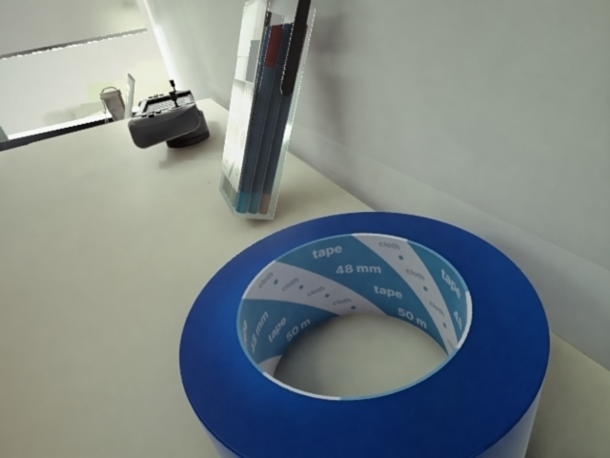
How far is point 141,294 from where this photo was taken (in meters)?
0.23

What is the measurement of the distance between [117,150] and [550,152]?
1.982 feet

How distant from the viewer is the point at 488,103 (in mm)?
153

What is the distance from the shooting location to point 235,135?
276 mm

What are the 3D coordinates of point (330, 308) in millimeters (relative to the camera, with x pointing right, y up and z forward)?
(13, -40, 180)

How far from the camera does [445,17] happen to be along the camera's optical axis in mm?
158

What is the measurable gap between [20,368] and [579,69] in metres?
0.28

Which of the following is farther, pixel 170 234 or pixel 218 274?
pixel 170 234

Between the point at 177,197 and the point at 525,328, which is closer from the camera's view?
the point at 525,328

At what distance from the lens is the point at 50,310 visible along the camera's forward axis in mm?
233

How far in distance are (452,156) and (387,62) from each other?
0.07 metres

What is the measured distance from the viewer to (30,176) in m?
0.54

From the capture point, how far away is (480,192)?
17.5 centimetres

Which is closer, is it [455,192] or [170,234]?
[455,192]

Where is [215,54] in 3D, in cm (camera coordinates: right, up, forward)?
(-16.4, 32.1, 66.3)

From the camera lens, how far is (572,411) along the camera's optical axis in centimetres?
12.6

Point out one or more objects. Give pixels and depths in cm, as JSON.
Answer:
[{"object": "blue tape roll", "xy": [230, 402], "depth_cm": 9.8}, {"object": "dark gray game controller", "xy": [184, 113], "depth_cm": 44.2}, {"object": "marker pen case", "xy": [284, 30], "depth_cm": 22.9}]

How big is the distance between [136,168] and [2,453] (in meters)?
0.38
